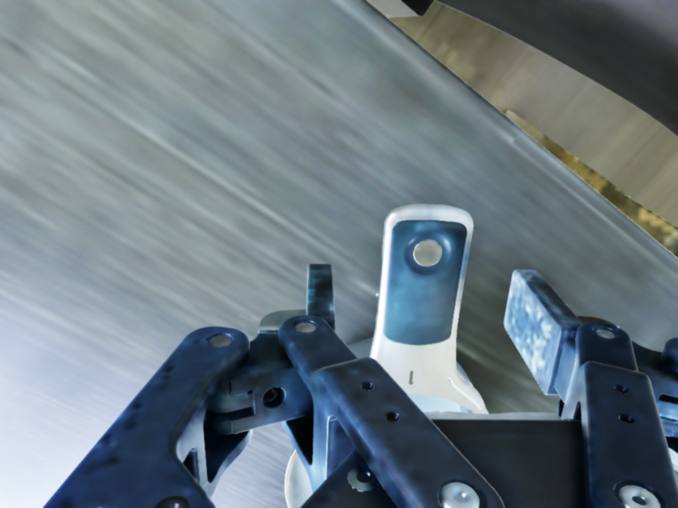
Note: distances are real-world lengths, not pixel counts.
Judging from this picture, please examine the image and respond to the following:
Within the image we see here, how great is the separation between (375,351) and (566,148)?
914 millimetres

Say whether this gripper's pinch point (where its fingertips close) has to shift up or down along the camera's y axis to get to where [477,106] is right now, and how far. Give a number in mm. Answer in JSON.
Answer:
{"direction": "up", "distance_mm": 65}

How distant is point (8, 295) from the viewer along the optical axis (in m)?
0.212

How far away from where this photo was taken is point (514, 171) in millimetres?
196

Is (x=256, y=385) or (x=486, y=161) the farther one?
(x=486, y=161)

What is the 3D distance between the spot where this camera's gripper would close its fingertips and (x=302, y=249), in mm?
56

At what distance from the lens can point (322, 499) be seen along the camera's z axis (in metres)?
0.078

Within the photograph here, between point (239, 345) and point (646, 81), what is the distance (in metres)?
0.206

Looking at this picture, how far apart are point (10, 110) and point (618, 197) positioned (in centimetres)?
52.0

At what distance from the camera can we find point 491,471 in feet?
0.274

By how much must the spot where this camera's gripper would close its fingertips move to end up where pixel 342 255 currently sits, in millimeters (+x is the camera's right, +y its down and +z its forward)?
(-25, -11, 38)

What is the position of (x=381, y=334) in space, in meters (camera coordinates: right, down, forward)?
(0.014, 0.027, 0.170)

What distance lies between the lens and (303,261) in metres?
0.209

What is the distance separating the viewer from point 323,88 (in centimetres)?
18.4

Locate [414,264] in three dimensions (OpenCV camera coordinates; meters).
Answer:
(0.024, 0.003, 0.159)

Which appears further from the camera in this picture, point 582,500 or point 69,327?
point 69,327

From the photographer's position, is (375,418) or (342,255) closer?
(375,418)

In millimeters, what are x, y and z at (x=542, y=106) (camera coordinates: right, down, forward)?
(369, -267, 927)

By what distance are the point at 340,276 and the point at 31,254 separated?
0.122 m

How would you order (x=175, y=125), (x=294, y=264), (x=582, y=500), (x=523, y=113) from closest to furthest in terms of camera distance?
(x=582, y=500) < (x=175, y=125) < (x=294, y=264) < (x=523, y=113)

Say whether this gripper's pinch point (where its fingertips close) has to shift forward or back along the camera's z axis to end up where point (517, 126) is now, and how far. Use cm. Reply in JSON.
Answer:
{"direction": "forward", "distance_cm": 2.0}

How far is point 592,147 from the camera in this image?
0.956m

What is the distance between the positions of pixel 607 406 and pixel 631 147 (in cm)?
102.8

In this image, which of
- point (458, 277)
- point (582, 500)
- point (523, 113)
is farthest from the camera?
point (523, 113)

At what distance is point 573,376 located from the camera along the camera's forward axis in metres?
0.115

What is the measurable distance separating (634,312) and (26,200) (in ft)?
0.822

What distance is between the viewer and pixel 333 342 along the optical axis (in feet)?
0.370
